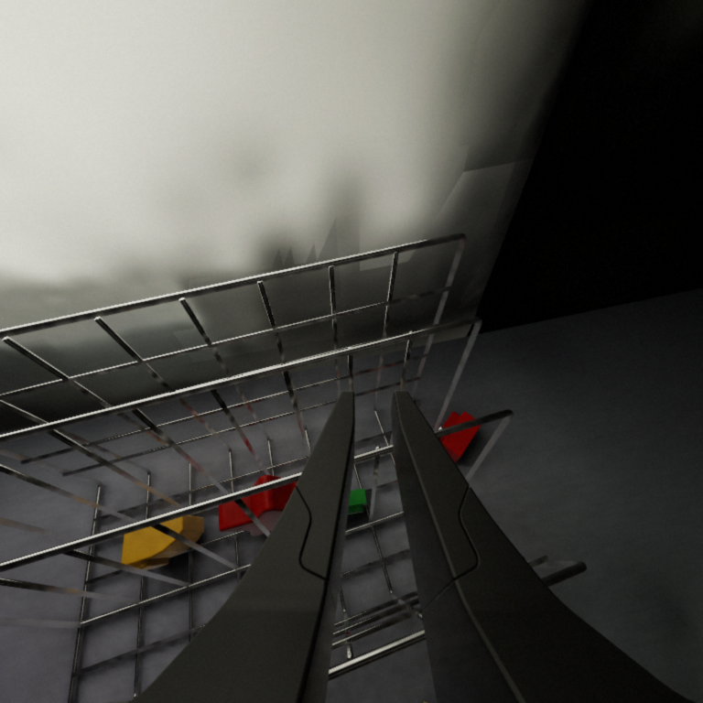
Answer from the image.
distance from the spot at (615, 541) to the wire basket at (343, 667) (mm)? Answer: 206 mm or so.
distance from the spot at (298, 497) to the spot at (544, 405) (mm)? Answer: 258 mm or so.
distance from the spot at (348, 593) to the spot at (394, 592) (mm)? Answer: 28 mm or so.
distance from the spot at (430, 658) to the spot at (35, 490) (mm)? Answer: 286 mm or so.
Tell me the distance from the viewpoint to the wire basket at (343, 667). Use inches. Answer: Depth: 4.0 in.
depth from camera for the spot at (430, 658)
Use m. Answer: Roughly 0.076 m.
